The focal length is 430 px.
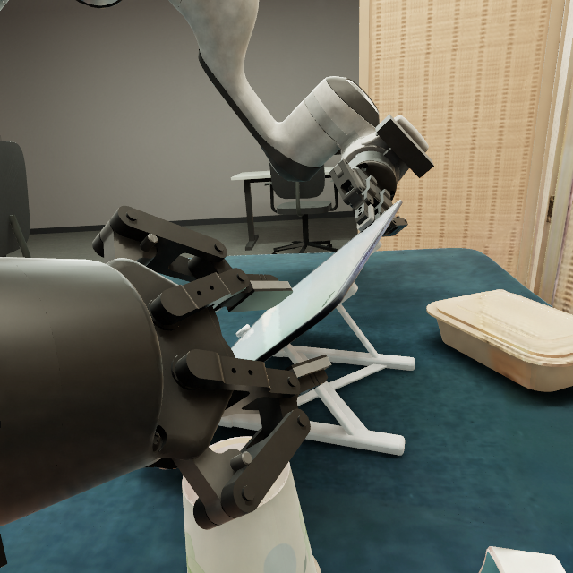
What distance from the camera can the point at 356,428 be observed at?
0.371 metres

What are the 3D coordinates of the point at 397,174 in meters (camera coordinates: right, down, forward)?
(0.161, -0.164, 0.631)

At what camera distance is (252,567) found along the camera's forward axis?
0.185 meters

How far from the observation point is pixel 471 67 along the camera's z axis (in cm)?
109.4

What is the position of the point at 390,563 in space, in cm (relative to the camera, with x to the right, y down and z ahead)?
(6.3, 16.8, 26.2)

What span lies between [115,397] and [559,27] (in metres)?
1.286

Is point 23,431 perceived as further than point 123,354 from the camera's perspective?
No

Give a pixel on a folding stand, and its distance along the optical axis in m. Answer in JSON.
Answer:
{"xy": [342, 433], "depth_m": 0.362}

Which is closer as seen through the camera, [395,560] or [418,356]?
[395,560]

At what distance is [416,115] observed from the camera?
1.171 m

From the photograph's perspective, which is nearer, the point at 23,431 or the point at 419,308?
the point at 23,431

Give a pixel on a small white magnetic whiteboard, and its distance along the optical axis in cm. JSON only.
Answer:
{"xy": [343, 277], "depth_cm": 28.8}

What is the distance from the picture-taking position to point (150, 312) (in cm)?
16.6

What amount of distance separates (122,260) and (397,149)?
1.634 ft

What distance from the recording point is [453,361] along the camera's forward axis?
48.9 cm

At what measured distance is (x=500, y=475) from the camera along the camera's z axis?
32.3 cm

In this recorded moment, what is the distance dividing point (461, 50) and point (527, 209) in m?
0.440

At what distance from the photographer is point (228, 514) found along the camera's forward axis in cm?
15.0

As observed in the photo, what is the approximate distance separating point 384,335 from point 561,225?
1.228 ft
